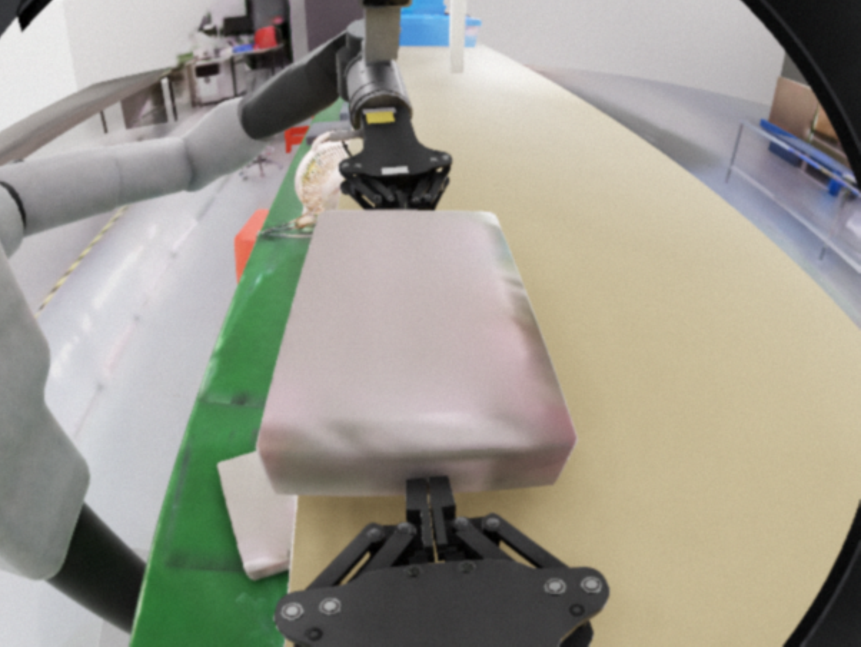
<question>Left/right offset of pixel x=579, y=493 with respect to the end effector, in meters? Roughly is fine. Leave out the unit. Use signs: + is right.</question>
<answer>0.08</answer>
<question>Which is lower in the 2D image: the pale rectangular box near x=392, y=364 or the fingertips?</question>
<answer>the fingertips</answer>
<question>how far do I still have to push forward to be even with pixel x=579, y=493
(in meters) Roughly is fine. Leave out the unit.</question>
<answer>0.02</answer>
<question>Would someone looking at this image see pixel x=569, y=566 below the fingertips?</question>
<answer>yes</answer>
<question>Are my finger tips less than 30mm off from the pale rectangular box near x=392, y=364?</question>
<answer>no</answer>
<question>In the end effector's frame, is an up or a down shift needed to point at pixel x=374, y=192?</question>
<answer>up</answer>
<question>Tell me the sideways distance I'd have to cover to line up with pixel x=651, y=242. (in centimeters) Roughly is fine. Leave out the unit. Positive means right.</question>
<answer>24</answer>
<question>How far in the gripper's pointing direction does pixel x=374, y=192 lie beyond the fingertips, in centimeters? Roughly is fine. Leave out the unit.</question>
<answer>22</answer>
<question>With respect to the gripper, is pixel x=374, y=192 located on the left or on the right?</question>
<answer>left</answer>
